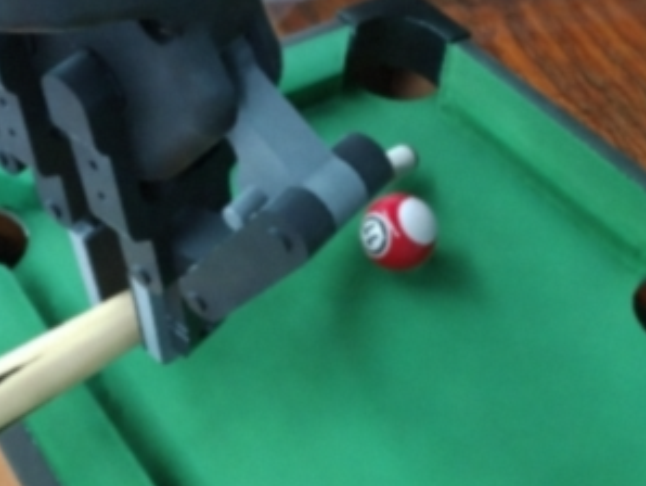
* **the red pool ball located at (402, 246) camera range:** 31cm
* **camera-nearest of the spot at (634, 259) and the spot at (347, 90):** The spot at (634, 259)
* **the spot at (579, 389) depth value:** 30cm
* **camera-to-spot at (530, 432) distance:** 29cm
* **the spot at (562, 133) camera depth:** 36cm
